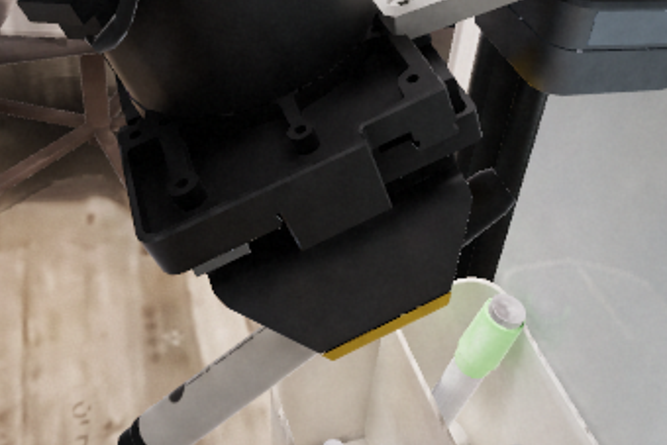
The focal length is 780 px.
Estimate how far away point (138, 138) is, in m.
0.150
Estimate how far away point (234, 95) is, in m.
0.146
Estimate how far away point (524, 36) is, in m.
0.178
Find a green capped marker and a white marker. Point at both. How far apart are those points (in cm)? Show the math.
Green capped marker: at (456, 387), depth ≈ 35.2 cm
White marker: at (197, 406), depth ≈ 23.1 cm
Difference across the image ≈ 8.1 cm
Depth difference = 35.2 - 23.1 = 12.1 cm
Straight-line distance = √(difference across the image² + depth difference²) = √(8.1² + 12.1²) = 14.6 cm
